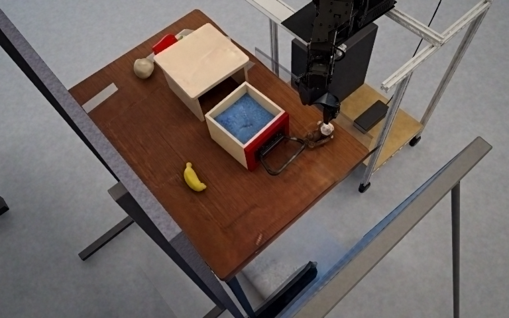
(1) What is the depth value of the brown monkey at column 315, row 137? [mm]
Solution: roughly 829 mm
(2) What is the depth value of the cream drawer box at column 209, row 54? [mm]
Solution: roughly 848 mm
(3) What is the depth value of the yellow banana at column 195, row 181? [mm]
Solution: roughly 795 mm
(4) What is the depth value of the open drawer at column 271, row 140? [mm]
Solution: roughly 790 mm
